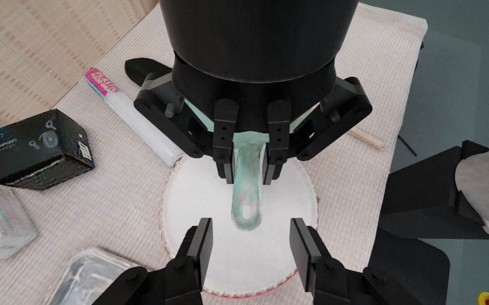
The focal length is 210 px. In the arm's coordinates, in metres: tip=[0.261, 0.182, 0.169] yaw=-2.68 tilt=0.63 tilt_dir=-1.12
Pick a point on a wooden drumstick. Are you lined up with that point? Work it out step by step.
Wooden drumstick: pixel (355, 133)
Spot straight below the gripper: (247, 234)
Offset right in the image ≈ 0.232 m
Offset up in the image ≈ 0.199 m
Image right, in the arm's axes = (cos(yaw), sin(yaw)) = (cos(-2.68), sin(-2.68)) = (-0.895, -0.445)
Image up, in the arm's axes = (-sin(yaw), cos(yaw)) = (0.445, -0.895)
Move = offset right × image right + offset up × image up = 0.232 × (-0.895, -0.445) + 0.199 × (0.445, -0.895) = (-0.119, -0.281) m
Target = tip + move = (0.261, 0.182) + (-0.119, -0.281) = (0.142, -0.099) m
Length of the move = √((-0.119)² + (-0.281)²) = 0.305 m
Lined up (within 0.02 m)? 0.305 ≥ 0.02, so no
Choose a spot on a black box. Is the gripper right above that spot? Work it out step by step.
Black box: pixel (29, 147)
Spot straight below the gripper: (247, 234)
Offset right in the image ≈ -0.367 m
Offset up in the image ≈ 0.139 m
Image right, in the arm's axes = (cos(yaw), sin(yaw)) = (cos(-2.68), sin(-2.68)) = (-0.895, -0.445)
Image up, in the arm's axes = (-sin(yaw), cos(yaw)) = (0.445, -0.895)
Move = offset right × image right + offset up × image up = -0.367 × (-0.895, -0.445) + 0.139 × (0.445, -0.895) = (0.390, 0.039) m
Target = tip + move = (0.261, 0.182) + (0.390, 0.039) = (0.651, 0.221) m
Length of the move = √(0.390² + 0.039²) = 0.392 m
Lined up (within 0.02 m)? 0.392 ≥ 0.02, so no
